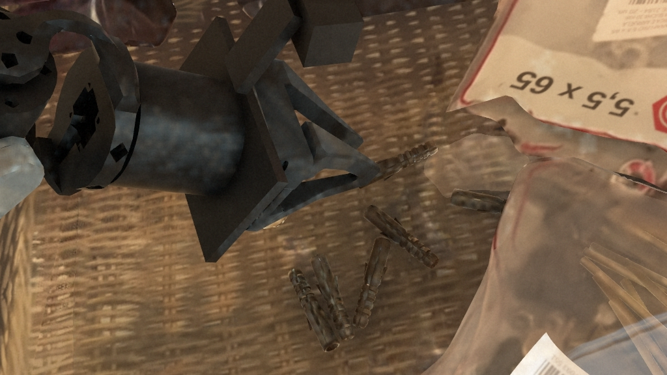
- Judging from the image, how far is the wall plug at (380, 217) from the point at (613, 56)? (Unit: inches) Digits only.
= 6.2
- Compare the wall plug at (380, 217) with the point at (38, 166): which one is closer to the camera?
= point at (38, 166)
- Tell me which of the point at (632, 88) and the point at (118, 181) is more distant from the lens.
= point at (632, 88)
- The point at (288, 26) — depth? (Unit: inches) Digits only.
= 14.1
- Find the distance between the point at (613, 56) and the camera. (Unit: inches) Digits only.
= 18.6
